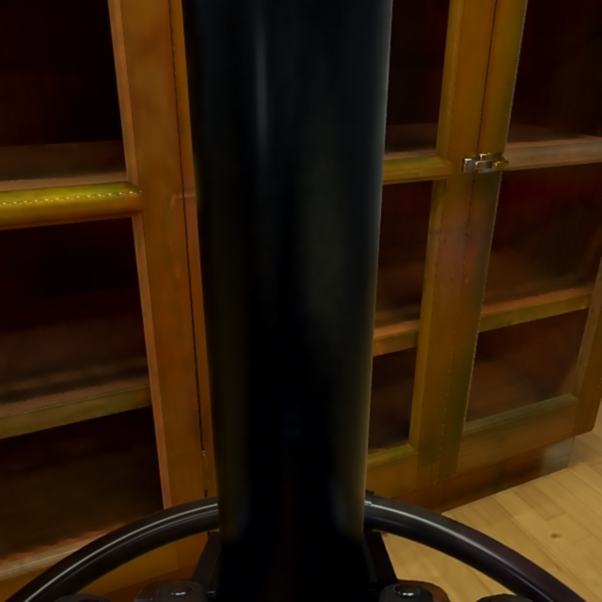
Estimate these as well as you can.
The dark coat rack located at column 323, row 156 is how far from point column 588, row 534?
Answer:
1377 mm
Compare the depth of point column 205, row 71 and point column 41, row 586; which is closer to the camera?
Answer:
Point column 205, row 71
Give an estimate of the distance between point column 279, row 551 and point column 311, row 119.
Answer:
95 mm
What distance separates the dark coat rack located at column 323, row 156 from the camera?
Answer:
99 mm
